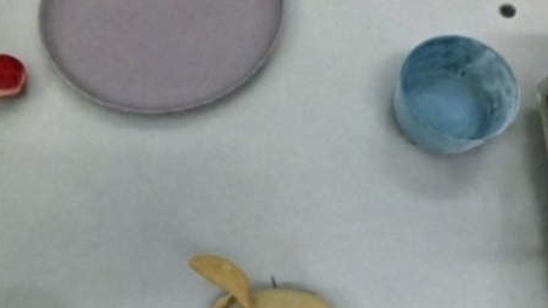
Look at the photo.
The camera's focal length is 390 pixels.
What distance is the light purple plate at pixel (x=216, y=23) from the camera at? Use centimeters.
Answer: Estimated at 44.5 centimeters.
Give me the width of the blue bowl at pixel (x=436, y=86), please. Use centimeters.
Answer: The blue bowl at pixel (x=436, y=86): about 11.7 centimeters.
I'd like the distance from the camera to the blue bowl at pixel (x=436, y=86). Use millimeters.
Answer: Roughly 428 millimeters from the viewpoint.
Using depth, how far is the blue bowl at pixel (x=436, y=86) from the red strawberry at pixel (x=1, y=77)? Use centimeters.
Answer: Looks like 44.4 centimeters.
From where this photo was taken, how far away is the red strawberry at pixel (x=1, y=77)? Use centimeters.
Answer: I'd estimate 38.4 centimeters.
